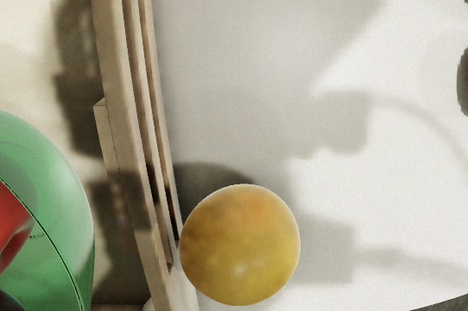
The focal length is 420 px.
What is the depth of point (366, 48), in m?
0.187
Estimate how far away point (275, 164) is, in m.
0.215
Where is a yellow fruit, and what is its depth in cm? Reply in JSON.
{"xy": [228, 239], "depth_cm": 17.6}
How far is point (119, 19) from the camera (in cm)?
13.2
